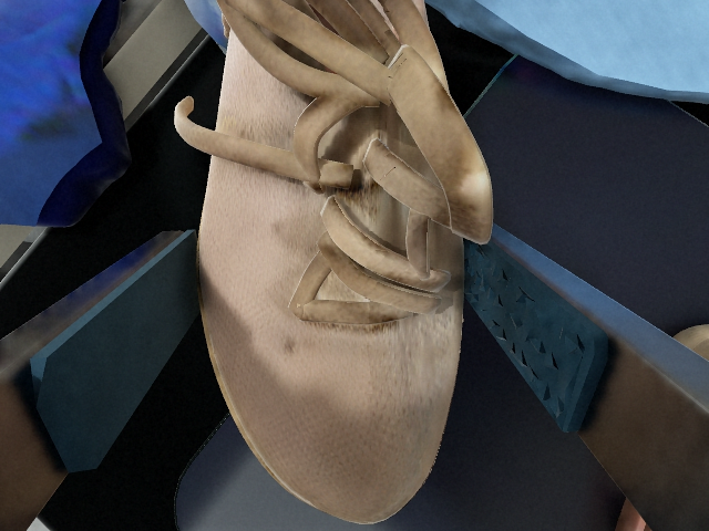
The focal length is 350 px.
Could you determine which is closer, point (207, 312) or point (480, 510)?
point (207, 312)

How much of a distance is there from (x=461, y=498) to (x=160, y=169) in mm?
245

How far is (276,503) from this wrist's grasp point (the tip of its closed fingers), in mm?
157

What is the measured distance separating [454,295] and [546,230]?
0.131 meters

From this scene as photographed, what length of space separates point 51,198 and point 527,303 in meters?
0.225

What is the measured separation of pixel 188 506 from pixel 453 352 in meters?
0.184

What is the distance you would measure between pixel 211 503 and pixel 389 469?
16.2cm

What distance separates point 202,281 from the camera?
0.083 metres

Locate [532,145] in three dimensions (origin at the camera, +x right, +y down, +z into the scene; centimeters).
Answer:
(9.8, -6.6, 19.3)

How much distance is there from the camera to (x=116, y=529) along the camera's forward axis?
0.625ft

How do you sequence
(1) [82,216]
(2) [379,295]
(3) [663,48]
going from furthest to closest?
(1) [82,216], (3) [663,48], (2) [379,295]

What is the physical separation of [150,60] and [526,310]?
0.833ft

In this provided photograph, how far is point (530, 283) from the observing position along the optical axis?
63 millimetres

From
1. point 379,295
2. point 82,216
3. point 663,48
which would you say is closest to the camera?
point 379,295

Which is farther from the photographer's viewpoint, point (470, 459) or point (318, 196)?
point (470, 459)

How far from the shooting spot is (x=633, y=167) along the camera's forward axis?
18.9 centimetres

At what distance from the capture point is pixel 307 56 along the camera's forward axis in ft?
0.212

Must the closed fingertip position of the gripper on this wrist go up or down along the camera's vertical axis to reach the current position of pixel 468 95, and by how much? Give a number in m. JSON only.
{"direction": "up", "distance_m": 0.096}

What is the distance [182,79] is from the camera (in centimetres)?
21.3

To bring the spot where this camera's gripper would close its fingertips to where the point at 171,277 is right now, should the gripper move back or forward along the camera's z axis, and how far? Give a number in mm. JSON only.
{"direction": "back", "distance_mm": 20}

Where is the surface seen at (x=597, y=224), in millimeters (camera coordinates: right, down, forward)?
(129, -22, 187)

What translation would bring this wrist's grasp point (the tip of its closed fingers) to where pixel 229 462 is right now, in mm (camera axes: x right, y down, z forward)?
(-60, 107, 90)

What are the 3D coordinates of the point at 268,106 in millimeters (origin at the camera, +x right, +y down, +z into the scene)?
(-17, -31, 68)

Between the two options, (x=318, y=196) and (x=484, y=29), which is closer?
(x=318, y=196)

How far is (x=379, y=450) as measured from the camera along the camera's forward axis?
73mm

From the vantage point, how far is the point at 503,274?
0.071m

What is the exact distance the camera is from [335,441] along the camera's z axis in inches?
2.88
